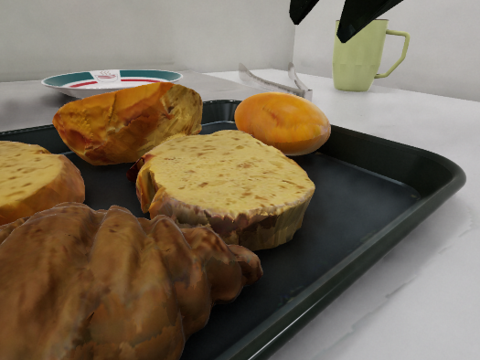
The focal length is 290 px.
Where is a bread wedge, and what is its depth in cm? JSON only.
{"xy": [86, 122], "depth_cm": 19.0}
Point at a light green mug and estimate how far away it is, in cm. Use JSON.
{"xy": [359, 66], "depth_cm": 48.1}
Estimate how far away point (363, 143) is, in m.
0.213
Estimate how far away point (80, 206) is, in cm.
10.3
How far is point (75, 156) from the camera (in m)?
0.229
